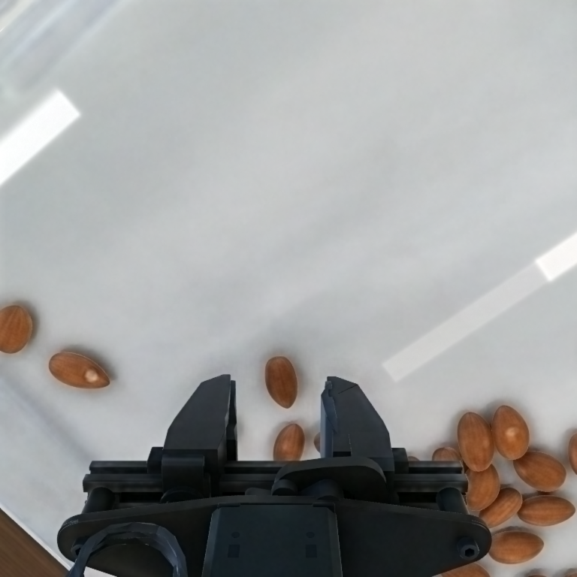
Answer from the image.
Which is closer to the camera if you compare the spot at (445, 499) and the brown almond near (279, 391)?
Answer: the spot at (445, 499)
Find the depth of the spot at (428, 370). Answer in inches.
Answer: around 9.5 inches
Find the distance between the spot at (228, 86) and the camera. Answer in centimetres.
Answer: around 21.0 centimetres
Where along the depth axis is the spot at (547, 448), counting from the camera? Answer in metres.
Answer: around 0.251 metres
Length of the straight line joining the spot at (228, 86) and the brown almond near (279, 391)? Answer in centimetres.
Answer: around 10.1 centimetres
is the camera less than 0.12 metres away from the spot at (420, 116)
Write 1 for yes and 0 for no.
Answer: 0
